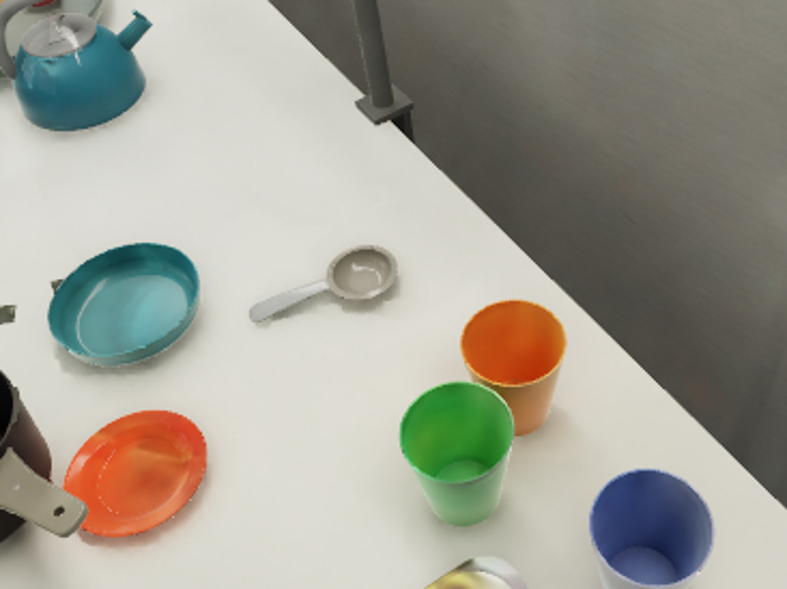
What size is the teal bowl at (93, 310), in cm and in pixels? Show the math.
Real size ≈ 12.1 cm
Edges: (49, 304), (199, 304)
Size in pixels = 199 − 49 = 150 px
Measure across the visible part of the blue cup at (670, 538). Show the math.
Real size ≈ 7.4 cm
Edges: (596, 557), (713, 528)
Size in pixels = √((713 − 596)² + (557 − 528)²) = 121 px
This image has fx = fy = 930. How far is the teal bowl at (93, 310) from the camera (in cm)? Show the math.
Depth = focal length × real size ÷ size in pixels = 930 × 12.1 ÷ 150 = 75.0 cm
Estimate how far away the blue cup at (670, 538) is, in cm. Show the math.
Depth = focal length × real size ÷ size in pixels = 930 × 7.4 ÷ 121 = 56.9 cm
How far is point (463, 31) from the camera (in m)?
1.360
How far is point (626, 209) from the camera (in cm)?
121.7
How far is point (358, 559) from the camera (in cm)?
61.8
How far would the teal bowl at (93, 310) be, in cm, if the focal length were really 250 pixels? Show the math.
Depth = focal length × real size ÷ size in pixels = 250 × 12.1 ÷ 150 = 20.2 cm
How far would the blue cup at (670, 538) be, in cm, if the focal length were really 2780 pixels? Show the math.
Depth = focal length × real size ÷ size in pixels = 2780 × 7.4 ÷ 121 = 170.0 cm
